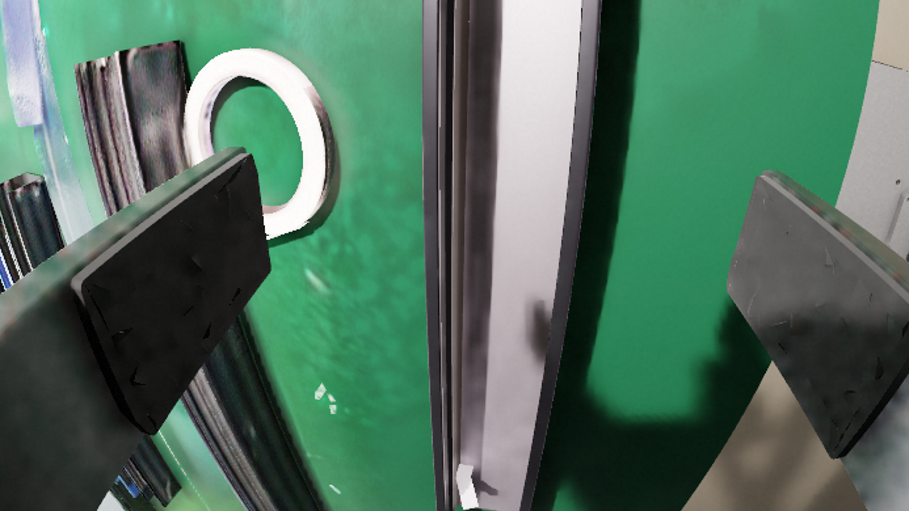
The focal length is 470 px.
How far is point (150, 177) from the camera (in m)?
0.219
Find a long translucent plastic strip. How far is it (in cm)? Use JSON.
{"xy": [71, 198], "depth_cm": 32.5}
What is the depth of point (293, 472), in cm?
35.4
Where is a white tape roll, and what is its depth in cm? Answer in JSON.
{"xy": [302, 97], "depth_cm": 21.2}
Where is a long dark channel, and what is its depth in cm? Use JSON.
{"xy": [485, 374], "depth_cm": 25.3}
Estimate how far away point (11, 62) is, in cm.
29.3
